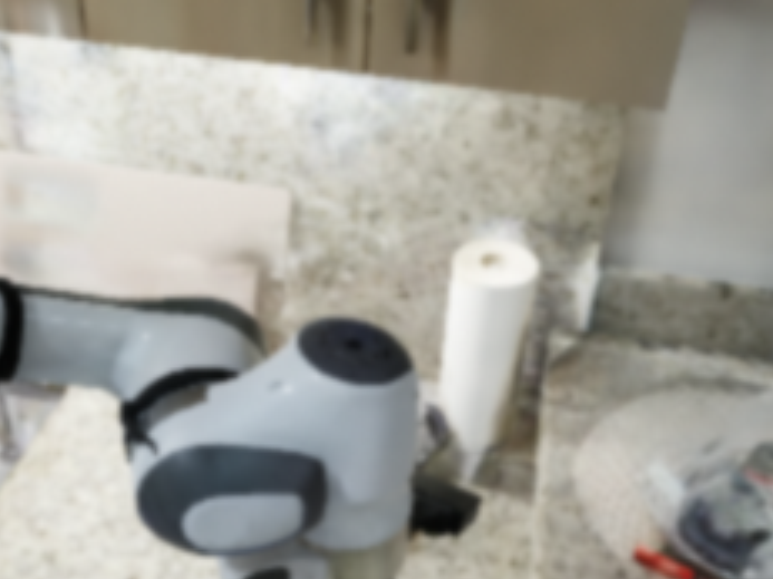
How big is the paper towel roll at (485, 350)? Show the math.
Physical size ≈ 28.3 cm
Edge pixels: (475, 444), (498, 241)
Size in the image = √((498 - 475)² + (444 - 241)²) = 204 px
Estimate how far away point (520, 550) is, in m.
1.226
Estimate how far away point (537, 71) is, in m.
0.902
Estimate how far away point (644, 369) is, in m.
1.346
